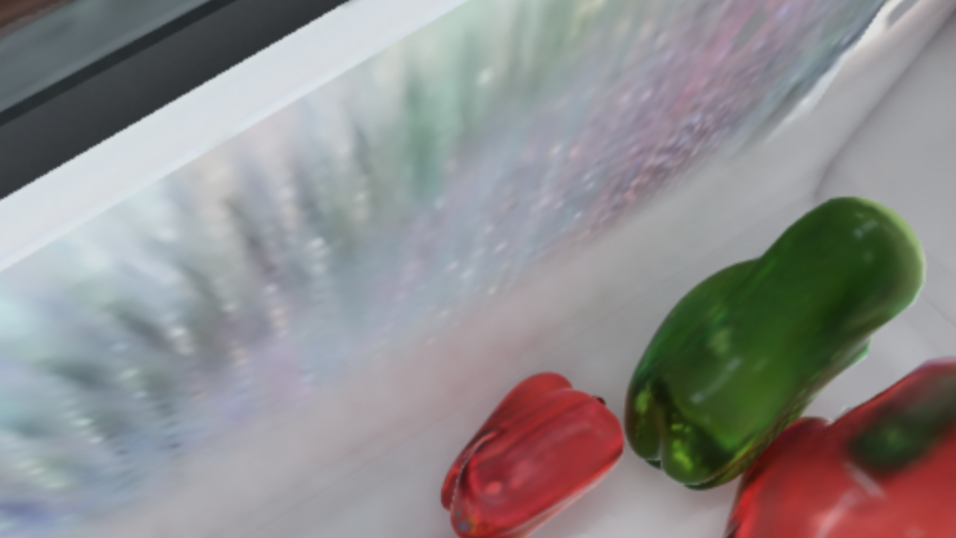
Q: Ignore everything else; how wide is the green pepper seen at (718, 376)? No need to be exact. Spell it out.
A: Seven centimetres
